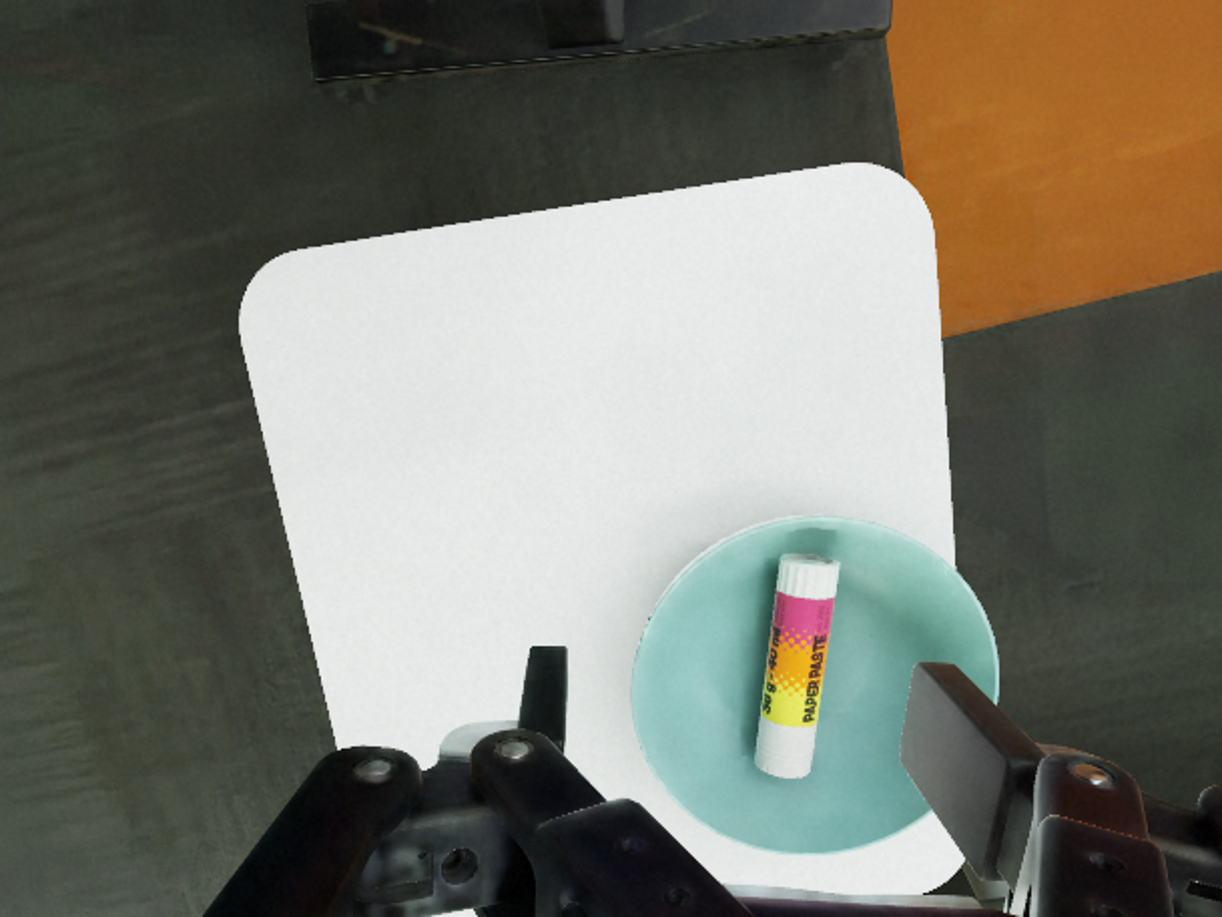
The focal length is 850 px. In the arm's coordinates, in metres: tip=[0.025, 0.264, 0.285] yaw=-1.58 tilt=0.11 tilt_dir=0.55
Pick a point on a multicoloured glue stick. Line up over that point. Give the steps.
Multicoloured glue stick: pixel (795, 627)
Going straight down, the gripper lands at: (666, 492)
Offset right in the picture ≈ 0.067 m
Offset up in the picture ≈ -0.059 m
Picture right, in the arm's axes = (cos(yaw), sin(yaw)) = (cos(-1.58), sin(-1.58)) = (-0.009, -1.000)
Picture up, in the arm's axes = (-sin(yaw), cos(yaw)) = (1.000, -0.009)
Move = offset right × picture right + offset up × picture up = 0.067 × (-0.009, -1.000) + (-0.059) × (1.000, -0.009) = (-0.060, -0.066) m
New position = tip + move = (0.025, 0.264) + (-0.060, -0.066) = (-0.035, 0.198) m
Length of the move = √((-0.060)² + (-0.066)²) = 0.089 m
Lined up already (within 0.02 m)? 0.089 ≥ 0.02, so no
